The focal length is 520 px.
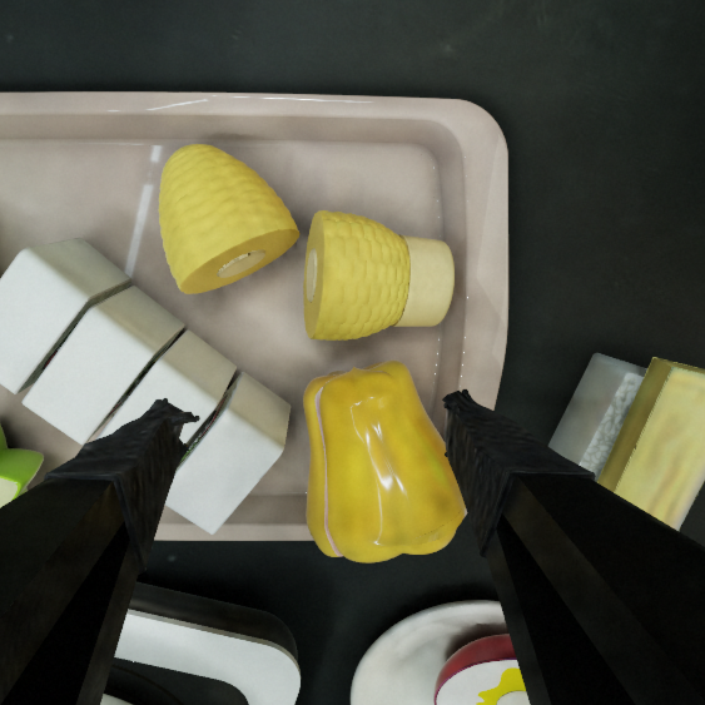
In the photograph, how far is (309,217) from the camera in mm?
168

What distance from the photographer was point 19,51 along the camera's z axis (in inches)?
5.94

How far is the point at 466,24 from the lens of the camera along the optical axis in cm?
15.6

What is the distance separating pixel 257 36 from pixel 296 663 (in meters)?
0.206

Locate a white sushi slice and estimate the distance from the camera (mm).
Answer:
(122,322), 142 mm

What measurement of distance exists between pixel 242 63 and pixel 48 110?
0.058 metres

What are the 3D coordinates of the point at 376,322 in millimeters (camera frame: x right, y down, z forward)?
(6, -9, 148)

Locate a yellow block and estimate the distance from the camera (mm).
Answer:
(665, 457), 167 mm

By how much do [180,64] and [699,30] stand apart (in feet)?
0.508

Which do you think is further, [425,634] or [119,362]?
[425,634]

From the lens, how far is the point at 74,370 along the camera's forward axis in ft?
0.463

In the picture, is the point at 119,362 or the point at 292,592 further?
the point at 292,592

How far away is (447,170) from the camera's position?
162 millimetres

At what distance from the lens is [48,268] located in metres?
0.134

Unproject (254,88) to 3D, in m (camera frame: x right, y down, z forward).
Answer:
(-0.030, -0.081, 0.158)

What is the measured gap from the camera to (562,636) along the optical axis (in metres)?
0.083

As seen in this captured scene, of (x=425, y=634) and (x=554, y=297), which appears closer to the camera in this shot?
(x=554, y=297)

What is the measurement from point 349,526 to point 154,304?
0.093 m

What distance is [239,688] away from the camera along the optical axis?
18.4 centimetres
